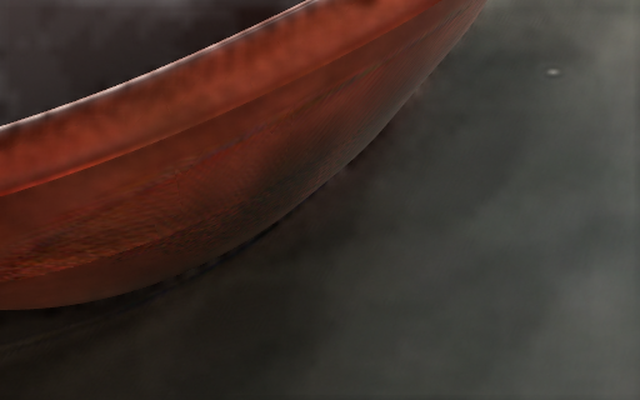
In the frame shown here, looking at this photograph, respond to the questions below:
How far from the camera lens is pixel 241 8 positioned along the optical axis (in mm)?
736

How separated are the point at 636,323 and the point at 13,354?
0.228 metres

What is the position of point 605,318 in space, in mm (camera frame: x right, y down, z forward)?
(95, 39, 603)

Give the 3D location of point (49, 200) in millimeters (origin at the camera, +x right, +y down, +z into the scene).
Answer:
(-80, 0, 534)

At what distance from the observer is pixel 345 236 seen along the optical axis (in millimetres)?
679

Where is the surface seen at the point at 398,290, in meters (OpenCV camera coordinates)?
(0.028, 0.032, 0.643)

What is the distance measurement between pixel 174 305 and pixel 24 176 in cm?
18.2

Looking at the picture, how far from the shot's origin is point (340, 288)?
0.652 metres

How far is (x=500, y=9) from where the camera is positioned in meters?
0.804

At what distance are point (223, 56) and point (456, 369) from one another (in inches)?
6.08

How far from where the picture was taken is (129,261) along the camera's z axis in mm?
596

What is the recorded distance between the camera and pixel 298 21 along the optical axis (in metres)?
0.509

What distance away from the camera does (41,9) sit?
0.784m

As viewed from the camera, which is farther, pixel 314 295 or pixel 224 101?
pixel 314 295

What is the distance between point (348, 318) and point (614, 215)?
4.10 inches

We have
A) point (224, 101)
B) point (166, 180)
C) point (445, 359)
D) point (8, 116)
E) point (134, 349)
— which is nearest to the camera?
point (224, 101)

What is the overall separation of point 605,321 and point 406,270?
8.3 cm

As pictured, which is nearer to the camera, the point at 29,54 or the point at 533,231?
the point at 533,231

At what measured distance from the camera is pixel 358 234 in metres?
0.679

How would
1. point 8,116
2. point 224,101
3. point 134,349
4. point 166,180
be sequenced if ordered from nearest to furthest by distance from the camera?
point 224,101
point 166,180
point 134,349
point 8,116

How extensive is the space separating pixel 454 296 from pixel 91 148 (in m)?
0.184

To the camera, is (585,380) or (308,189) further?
(308,189)

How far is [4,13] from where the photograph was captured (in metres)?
0.790
